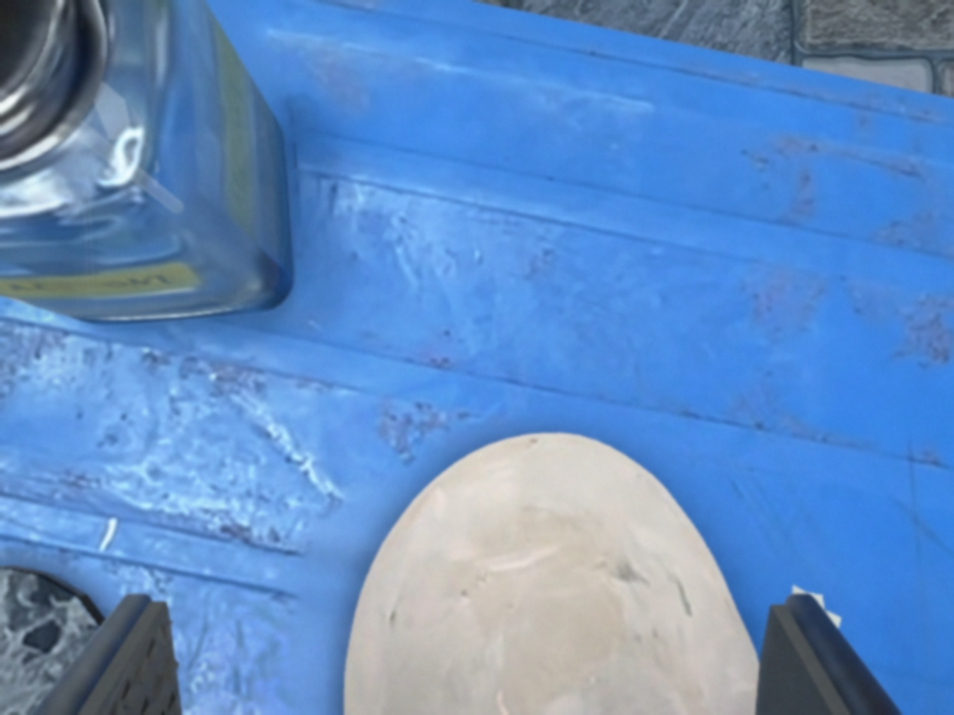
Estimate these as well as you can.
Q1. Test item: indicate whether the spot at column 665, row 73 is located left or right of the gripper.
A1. right

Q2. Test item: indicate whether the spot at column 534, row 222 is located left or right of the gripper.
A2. right

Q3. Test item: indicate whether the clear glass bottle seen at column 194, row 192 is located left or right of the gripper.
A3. left

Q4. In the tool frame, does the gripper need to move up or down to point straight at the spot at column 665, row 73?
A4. up

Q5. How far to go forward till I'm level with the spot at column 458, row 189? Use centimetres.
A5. 11.8

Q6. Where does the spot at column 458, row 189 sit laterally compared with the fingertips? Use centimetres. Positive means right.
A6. -0.4

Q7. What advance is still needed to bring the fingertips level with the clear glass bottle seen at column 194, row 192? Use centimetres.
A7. 3.6

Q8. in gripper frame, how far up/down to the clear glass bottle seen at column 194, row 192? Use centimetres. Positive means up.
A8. 6.3

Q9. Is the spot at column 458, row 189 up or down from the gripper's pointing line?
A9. up

